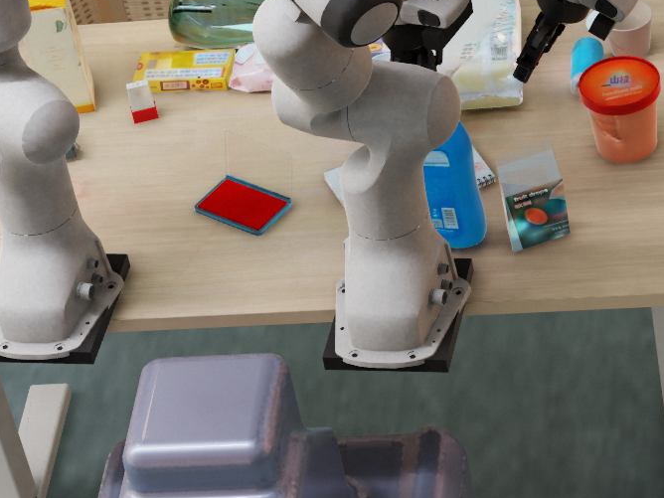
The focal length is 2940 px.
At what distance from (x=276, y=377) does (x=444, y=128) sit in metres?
0.455

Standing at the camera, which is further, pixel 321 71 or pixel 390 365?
pixel 390 365

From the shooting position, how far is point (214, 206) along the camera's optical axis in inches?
167.30

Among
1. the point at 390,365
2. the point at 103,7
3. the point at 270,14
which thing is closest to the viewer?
the point at 270,14

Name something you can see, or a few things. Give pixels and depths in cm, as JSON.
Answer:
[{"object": "clear container", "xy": [522, 218], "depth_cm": 404.5}, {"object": "red capped stamp", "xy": [141, 100], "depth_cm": 442.1}, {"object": "orange tub", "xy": [617, 134], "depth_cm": 414.6}]

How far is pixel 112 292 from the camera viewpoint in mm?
4113

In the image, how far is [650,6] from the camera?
445.3 centimetres

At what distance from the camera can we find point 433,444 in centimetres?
434.3

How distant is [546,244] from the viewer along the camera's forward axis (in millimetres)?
4082

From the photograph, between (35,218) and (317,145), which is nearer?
(35,218)

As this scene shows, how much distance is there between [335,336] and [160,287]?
0.310m

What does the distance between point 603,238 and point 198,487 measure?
66.4 cm

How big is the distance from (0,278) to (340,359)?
497 mm

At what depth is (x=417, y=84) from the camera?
3741 millimetres

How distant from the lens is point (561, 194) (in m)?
4.040

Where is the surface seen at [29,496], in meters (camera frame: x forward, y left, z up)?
(4.888, 0.503, -0.411)

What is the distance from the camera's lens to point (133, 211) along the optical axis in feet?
14.065

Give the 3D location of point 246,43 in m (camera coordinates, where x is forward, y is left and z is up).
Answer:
(4.507, 0.132, 0.315)
